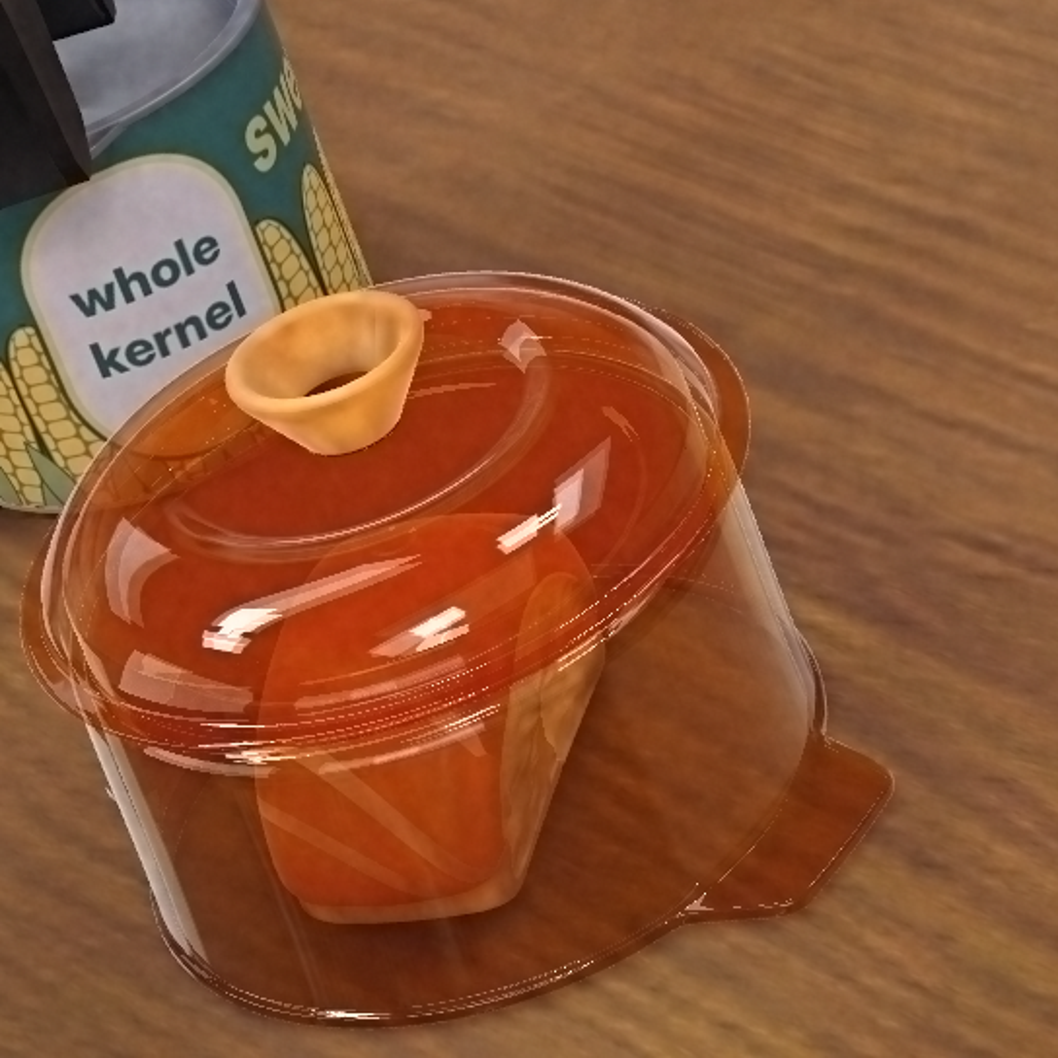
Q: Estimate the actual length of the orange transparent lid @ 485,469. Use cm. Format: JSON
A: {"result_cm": 8.7}
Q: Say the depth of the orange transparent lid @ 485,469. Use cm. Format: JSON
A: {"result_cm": 53.1}
